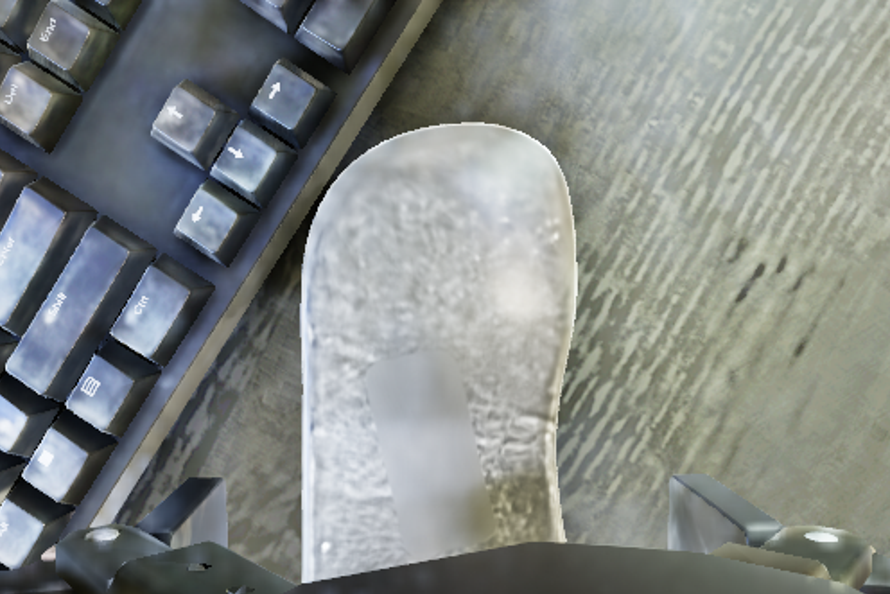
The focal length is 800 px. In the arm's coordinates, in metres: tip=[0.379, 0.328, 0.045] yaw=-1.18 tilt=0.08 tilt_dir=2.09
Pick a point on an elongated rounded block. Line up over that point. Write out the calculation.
Elongated rounded block: at (436, 462)
Where the gripper would land: (449, 477)
Error right in the image ≈ -0.003 m
Error up in the image ≈ 0.003 m
Image right, in the arm's axes = (cos(yaw), sin(yaw)) = (cos(-1.18), sin(-1.18)) = (0.381, -0.925)
Image up, in the arm's axes = (-sin(yaw), cos(yaw)) = (0.925, 0.381)
Move = error right · image right + error up · image up = -0.003 · (0.381, -0.925) + 0.003 · (0.925, 0.381) = (0.002, 0.004) m
Target = tip + move = (0.379, 0.328) + (0.002, 0.004) = (0.381, 0.332) m
Length of the move = √(0.002² + 0.004²) = 0.004 m
Lined up before the move (within 0.02 m)? 0.004 < 0.02, so yes
